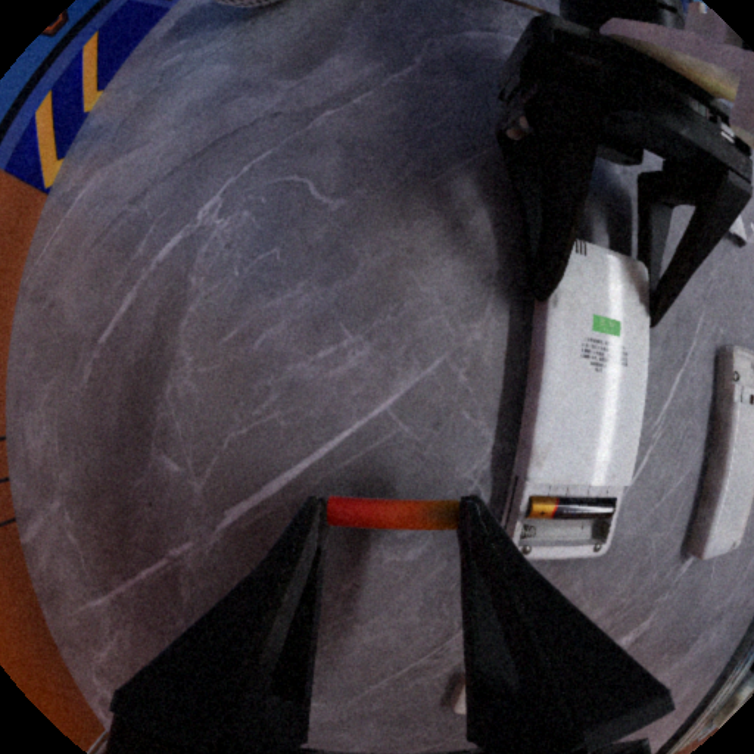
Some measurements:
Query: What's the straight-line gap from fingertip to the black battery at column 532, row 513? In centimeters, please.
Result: 5.9
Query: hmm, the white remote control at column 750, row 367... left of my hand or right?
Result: right
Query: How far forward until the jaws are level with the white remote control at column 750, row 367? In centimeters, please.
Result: 5.0
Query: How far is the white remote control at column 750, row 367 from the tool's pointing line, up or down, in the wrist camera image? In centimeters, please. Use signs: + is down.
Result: -2.7
